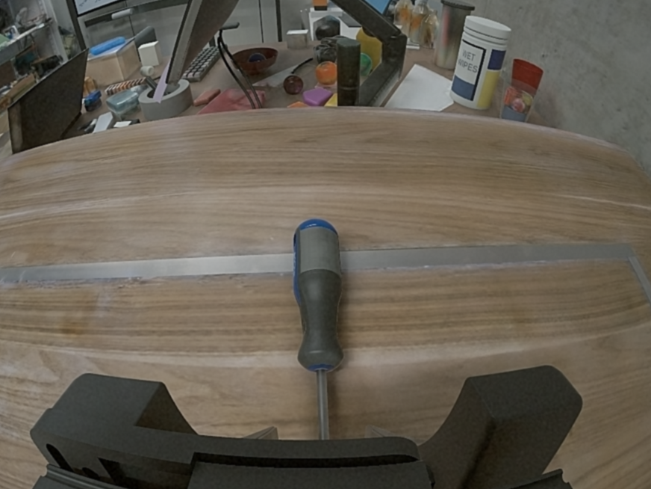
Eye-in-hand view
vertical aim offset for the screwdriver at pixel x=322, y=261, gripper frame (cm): up 4.8
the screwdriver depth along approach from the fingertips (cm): 10.1
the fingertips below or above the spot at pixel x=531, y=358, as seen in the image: below
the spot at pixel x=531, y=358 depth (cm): 21.0
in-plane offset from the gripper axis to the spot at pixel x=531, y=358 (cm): right 15.8 and down 1.3
